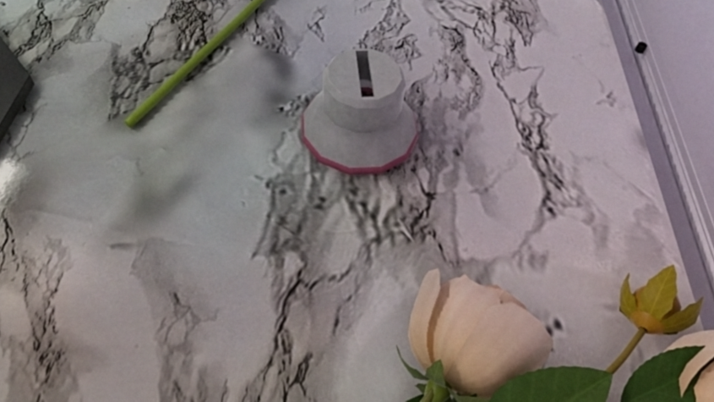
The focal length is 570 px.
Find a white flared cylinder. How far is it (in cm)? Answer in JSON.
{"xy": [373, 134], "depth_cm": 31.1}
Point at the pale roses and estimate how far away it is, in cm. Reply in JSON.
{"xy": [486, 355], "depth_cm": 20.7}
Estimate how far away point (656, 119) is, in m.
0.408
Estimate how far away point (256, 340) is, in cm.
25.8
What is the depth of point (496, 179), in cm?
32.5
